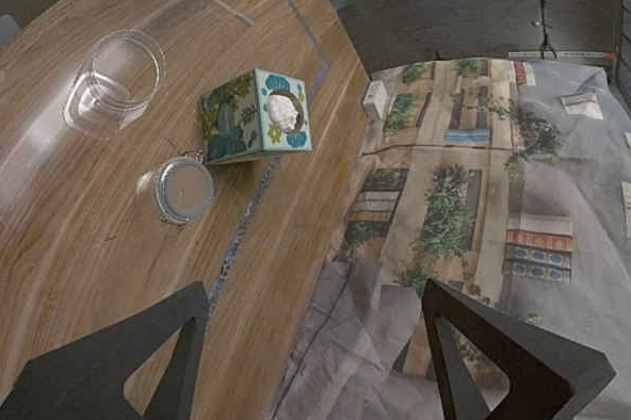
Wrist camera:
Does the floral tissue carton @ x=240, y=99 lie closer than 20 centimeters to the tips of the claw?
no

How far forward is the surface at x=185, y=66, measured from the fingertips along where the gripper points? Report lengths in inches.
approx. 14.6 inches

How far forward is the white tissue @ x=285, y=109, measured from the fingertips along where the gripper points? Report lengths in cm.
approx. 31.3 centimeters

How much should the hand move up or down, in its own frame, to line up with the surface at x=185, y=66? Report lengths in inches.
up 4.4 inches

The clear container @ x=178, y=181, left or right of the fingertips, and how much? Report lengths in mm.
left 152 millimeters

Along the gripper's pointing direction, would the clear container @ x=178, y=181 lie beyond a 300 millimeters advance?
no

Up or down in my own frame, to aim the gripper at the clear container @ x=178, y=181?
down

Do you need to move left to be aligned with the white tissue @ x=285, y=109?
yes

